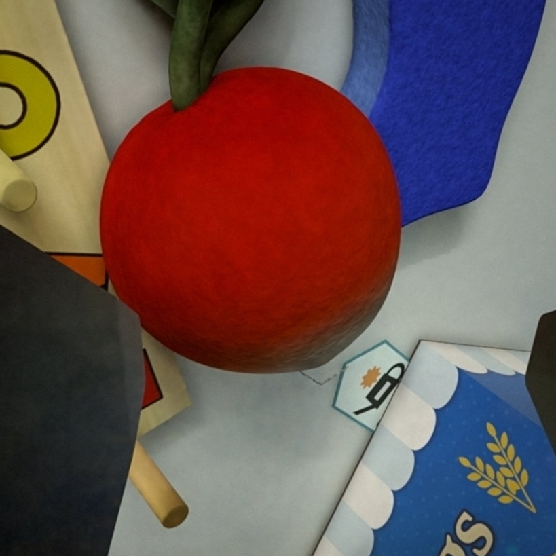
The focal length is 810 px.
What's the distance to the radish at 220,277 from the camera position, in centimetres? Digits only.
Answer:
17.1
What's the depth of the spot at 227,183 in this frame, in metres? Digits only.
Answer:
0.168
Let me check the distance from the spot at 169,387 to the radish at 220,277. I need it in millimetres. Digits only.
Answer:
79
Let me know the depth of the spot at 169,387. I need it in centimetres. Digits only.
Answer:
24.0
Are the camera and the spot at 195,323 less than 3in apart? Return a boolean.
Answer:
False
